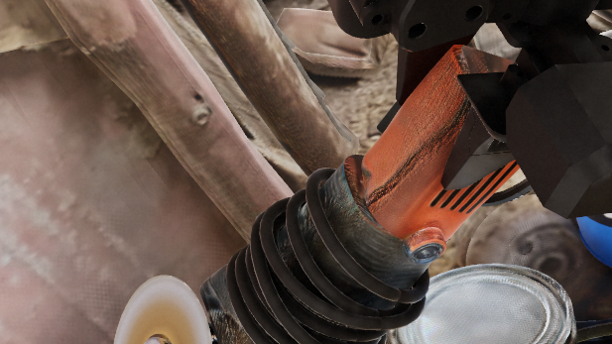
> Is point column 385, row 250 out past 300mm from the camera?
Yep
> How far does the camera sit from point column 328, row 326?
476mm
> Estimate depth: point column 121, row 329.
551mm
> Which is closer: point column 598, row 39, point column 501, row 311?
Point column 598, row 39
> From where this photo was taken, how far away is point column 550, row 10?
362mm
